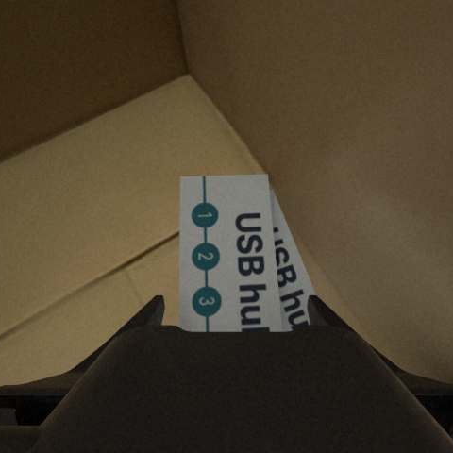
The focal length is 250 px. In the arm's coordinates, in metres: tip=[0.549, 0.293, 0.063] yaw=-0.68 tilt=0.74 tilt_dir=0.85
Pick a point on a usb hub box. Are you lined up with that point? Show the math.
Usb hub box: pixel (231, 206)
Spot straight below the gripper: (234, 300)
Error right in the picture ≈ -0.002 m
Error up in the picture ≈ 0.068 m
Picture right, in the arm's axes = (cos(yaw), sin(yaw)) = (cos(-0.68), sin(-0.68)) = (0.778, -0.629)
Picture up, in the arm's axes = (-sin(yaw), cos(yaw)) = (0.629, 0.778)
Move = error right · picture right + error up · picture up = -0.002 · (0.778, -0.629) + 0.068 · (0.629, 0.778) = (0.041, 0.054) m
Goal = tip + move = (0.549, 0.293) + (0.041, 0.054) = (0.590, 0.347) m
Distance to move = √(0.041² + 0.054²) = 0.068 m
Lined up (within 0.02 m)? 0.068 ≥ 0.02, so no
